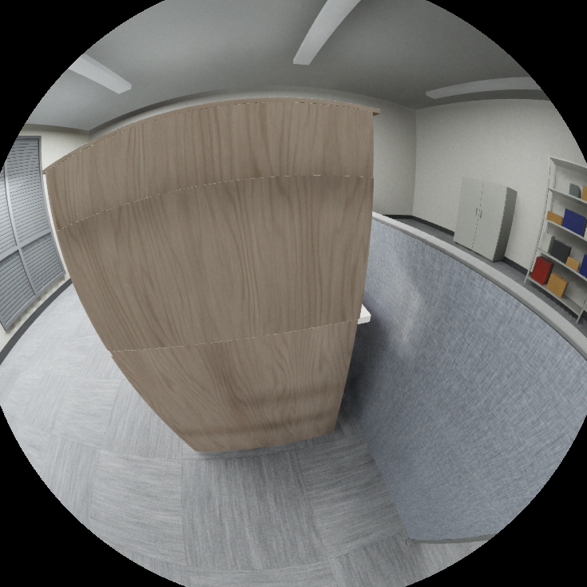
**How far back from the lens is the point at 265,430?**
670 millimeters.

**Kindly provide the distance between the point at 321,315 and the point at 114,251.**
421 millimeters.

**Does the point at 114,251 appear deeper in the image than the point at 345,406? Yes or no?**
No.

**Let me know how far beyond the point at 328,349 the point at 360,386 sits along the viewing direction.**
274 millimeters.

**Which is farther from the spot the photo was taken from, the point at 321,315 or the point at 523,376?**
The point at 321,315.

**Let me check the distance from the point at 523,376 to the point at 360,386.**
662 millimeters.

